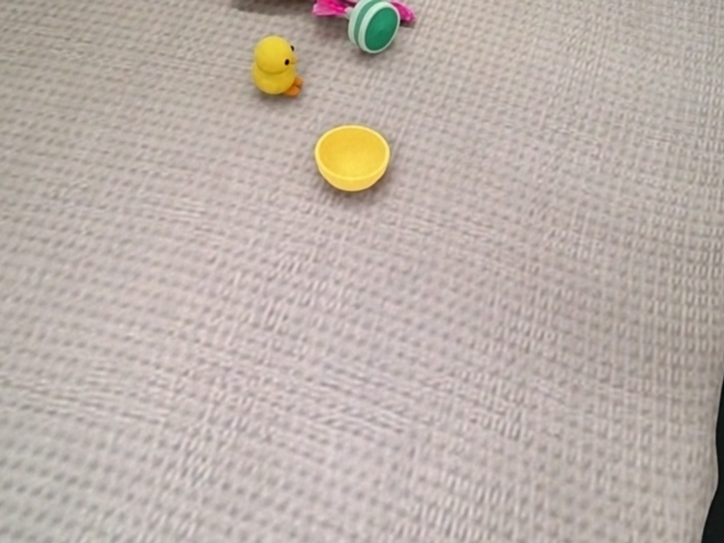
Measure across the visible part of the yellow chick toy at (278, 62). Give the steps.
Physical span ≈ 3.7 cm
Edges: (275, 93), (281, 38)
Apparent span = sqrt((281 - 275)^2 + (93 - 38)^2) = 55 px
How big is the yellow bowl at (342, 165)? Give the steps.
Physical span ≈ 4.8 cm
Edges: (315, 158), (389, 158)
Apparent span = 389 - 315 = 74 px
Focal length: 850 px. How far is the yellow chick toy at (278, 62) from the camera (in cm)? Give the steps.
Distance from the camera = focal length * physical span / apparent span = 850 * 3.7 / 55 = 57.2 cm
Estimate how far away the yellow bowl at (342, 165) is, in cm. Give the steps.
Distance from the camera = focal length * physical span / apparent span = 850 * 4.8 / 74 = 55.1 cm
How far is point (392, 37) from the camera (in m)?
0.639
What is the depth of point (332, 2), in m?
0.644
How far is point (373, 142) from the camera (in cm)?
57.1
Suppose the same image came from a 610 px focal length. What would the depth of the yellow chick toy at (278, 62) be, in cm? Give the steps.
Distance from the camera = focal length * physical span / apparent span = 610 * 3.7 / 55 = 41.0 cm
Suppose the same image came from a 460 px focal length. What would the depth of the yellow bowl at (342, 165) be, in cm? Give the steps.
Distance from the camera = focal length * physical span / apparent span = 460 * 4.8 / 74 = 29.8 cm
